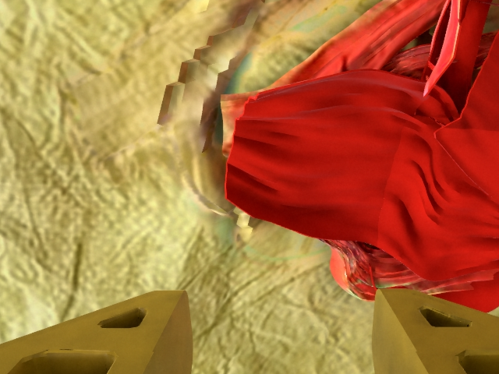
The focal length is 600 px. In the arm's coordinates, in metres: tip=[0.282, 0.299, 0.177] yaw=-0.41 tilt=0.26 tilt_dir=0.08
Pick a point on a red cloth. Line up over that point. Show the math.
Red cloth: at (468, 241)
Going straight down, the gripper lands at: (194, 92)
Offset right in the picture ≈ 0.096 m
Offset up in the picture ≈ -0.063 m
Picture right, in the arm's axes = (cos(yaw), sin(yaw)) = (cos(-0.41), sin(-0.41)) = (0.917, -0.399)
Picture up, in the arm's axes = (-sin(yaw), cos(yaw)) = (0.399, 0.917)
Move = offset right × picture right + offset up × picture up = 0.096 × (0.917, -0.399) + (-0.063) × (0.399, 0.917) = (0.063, -0.096) m
Goal = tip + move = (0.282, 0.299) + (0.063, -0.096) = (0.345, 0.203) m
Distance to move = √(0.063² + (-0.096)²) = 0.115 m
Lined up already (within 0.02 m)? 0.115 ≥ 0.02, so no
